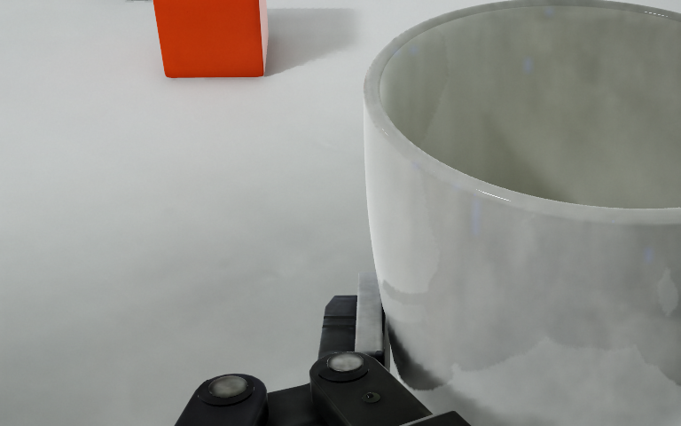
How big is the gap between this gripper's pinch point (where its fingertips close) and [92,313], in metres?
0.141

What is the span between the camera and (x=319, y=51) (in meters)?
0.387

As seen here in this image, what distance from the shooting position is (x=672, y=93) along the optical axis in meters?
0.141

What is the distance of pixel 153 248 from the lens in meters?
0.262

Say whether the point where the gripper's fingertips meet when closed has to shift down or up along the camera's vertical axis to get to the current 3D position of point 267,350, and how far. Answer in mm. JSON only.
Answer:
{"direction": "down", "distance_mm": 23}

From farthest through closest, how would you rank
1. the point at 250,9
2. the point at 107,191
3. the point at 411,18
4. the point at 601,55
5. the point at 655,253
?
the point at 411,18, the point at 250,9, the point at 107,191, the point at 601,55, the point at 655,253

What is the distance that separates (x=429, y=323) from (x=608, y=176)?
65mm

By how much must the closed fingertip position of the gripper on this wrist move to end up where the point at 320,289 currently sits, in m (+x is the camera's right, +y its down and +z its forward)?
(-0.050, 0.006, 0.078)

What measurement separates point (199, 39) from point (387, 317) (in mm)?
249

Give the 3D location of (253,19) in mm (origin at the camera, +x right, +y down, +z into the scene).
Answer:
(-41, -91, 345)

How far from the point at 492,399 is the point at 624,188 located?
6.4cm

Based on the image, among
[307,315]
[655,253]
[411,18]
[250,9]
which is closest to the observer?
[655,253]

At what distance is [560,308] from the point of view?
0.100 meters

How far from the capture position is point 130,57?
381 mm

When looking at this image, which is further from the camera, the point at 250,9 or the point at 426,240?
the point at 250,9

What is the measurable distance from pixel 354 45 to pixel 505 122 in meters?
0.247

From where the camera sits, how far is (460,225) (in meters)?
0.100

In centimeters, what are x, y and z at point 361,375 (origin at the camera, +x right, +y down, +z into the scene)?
(0.3, 2.6, 11.5)

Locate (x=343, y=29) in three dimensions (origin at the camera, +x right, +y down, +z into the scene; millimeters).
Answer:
(2, -102, 409)

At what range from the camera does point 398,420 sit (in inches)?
4.11

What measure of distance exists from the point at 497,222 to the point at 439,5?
0.365 metres

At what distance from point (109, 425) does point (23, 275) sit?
0.246 feet

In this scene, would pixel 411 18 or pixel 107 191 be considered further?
pixel 411 18

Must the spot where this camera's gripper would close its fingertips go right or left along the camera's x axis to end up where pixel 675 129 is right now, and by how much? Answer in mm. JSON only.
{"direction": "right", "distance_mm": 23}

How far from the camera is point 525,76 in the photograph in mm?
152

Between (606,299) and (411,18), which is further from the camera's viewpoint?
(411,18)

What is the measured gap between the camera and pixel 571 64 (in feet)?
0.490
